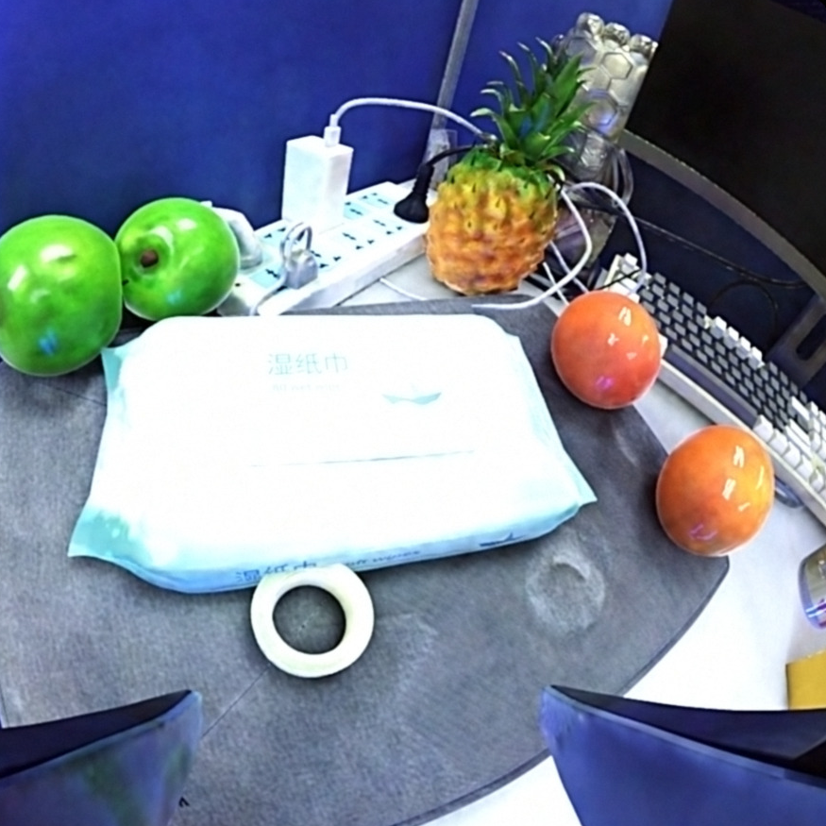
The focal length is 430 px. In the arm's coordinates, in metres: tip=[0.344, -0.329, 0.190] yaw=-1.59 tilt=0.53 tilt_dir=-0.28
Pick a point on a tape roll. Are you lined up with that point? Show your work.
Tape roll: pixel (355, 607)
Where the gripper would land: (328, 709)
Offset right in the picture ≈ 0.008 m
Offset up in the picture ≈ 0.040 m
Picture right, in the arm's axes = (cos(yaw), sin(yaw)) = (cos(-1.59), sin(-1.59)) = (-0.019, -1.000)
Picture up, in the arm's axes = (-sin(yaw), cos(yaw)) = (1.000, -0.019)
Move = offset right · picture right + offset up · picture up = 0.008 · (-0.019, -1.000) + 0.040 · (1.000, -0.019) = (0.040, -0.009) m
New position = tip + move = (0.344, -0.329) + (0.040, -0.009) = (0.384, -0.338) m
Length of the move = √(0.040² + (-0.009)²) = 0.041 m
Lined up (within 0.02 m)? 0.041 ≥ 0.02, so no
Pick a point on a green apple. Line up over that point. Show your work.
Green apple: pixel (33, 313)
Where the gripper would land: (328, 709)
Offset right in the picture ≈ -0.139 m
Offset up in the picture ≈ 0.127 m
Picture right, in the arm's axes = (cos(yaw), sin(yaw)) = (cos(-1.59), sin(-1.59)) = (-0.019, -1.000)
Picture up, in the arm's axes = (-sin(yaw), cos(yaw)) = (1.000, -0.019)
Move = offset right · picture right + offset up · picture up = -0.139 · (-0.019, -1.000) + 0.127 · (1.000, -0.019) = (0.130, 0.137) m
New position = tip + move = (0.344, -0.329) + (0.130, 0.137) = (0.474, -0.192) m
Length of the move = √(0.130² + 0.137²) = 0.189 m
Lined up to begin with (within 0.02 m)? 0.189 ≥ 0.02, so no
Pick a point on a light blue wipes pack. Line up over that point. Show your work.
Light blue wipes pack: pixel (410, 472)
Where the gripper would land: (328, 709)
Offset right in the picture ≈ 0.027 m
Offset up in the picture ≈ 0.092 m
Picture right, in the arm's axes = (cos(yaw), sin(yaw)) = (cos(-1.59), sin(-1.59)) = (-0.019, -1.000)
Picture up, in the arm's axes = (-sin(yaw), cos(yaw)) = (1.000, -0.019)
Move = offset right · picture right + offset up · picture up = 0.027 · (-0.019, -1.000) + 0.092 · (1.000, -0.019) = (0.091, -0.029) m
New position = tip + move = (0.344, -0.329) + (0.091, -0.029) = (0.435, -0.358) m
Length of the move = √(0.091² + (-0.029)²) = 0.096 m
Lined up to begin with (within 0.02 m)? 0.096 ≥ 0.02, so no
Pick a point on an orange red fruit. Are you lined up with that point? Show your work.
Orange red fruit: pixel (705, 502)
Where the gripper would land: (328, 709)
Offset right in the picture ≈ 0.185 m
Offset up in the picture ≈ 0.073 m
Picture right, in the arm's axes = (cos(yaw), sin(yaw)) = (cos(-1.59), sin(-1.59)) = (-0.019, -1.000)
Picture up, in the arm's axes = (-sin(yaw), cos(yaw)) = (1.000, -0.019)
Move = offset right · picture right + offset up · picture up = 0.185 · (-0.019, -1.000) + 0.073 · (1.000, -0.019) = (0.069, -0.186) m
New position = tip + move = (0.344, -0.329) + (0.069, -0.186) = (0.413, -0.515) m
Length of the move = √(0.069² + (-0.186)²) = 0.198 m
Lined up (within 0.02 m)? 0.198 ≥ 0.02, so no
